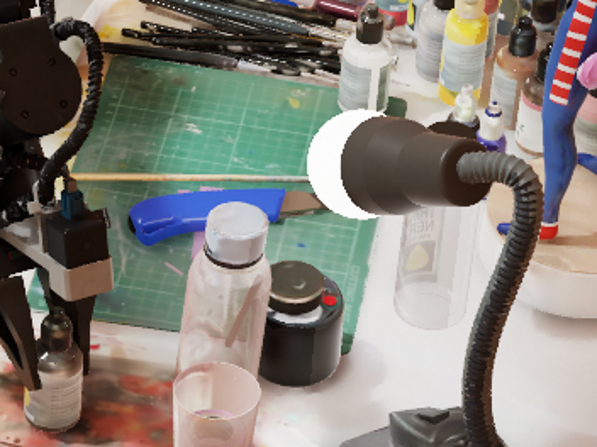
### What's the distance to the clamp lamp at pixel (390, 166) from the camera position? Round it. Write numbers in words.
six feet

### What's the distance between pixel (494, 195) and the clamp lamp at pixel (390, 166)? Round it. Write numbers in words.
one foot

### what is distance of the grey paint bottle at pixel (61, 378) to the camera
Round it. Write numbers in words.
seven feet

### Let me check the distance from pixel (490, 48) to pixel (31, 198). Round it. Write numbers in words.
two feet

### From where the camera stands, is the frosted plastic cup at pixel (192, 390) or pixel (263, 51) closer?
the frosted plastic cup at pixel (192, 390)

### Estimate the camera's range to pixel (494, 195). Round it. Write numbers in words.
eight feet

